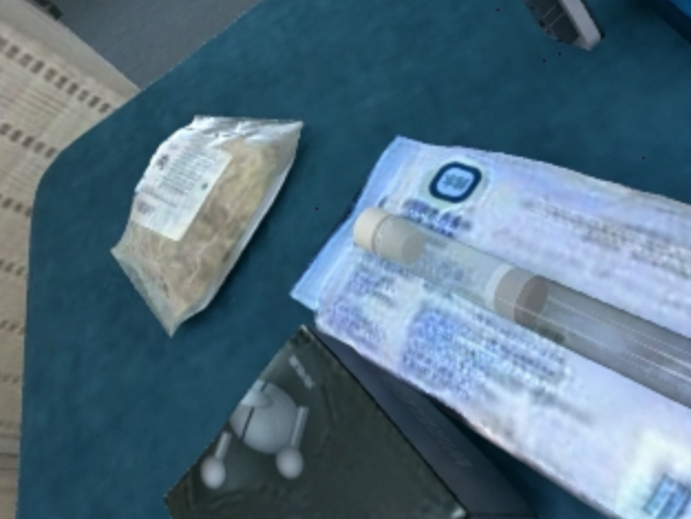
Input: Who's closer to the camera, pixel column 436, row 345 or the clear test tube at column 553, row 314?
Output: the clear test tube at column 553, row 314
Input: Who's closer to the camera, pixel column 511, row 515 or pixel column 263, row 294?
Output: pixel column 511, row 515
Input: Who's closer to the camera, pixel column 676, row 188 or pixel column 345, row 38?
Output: pixel column 676, row 188
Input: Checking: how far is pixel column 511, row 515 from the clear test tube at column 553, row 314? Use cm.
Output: 8.3 centimeters
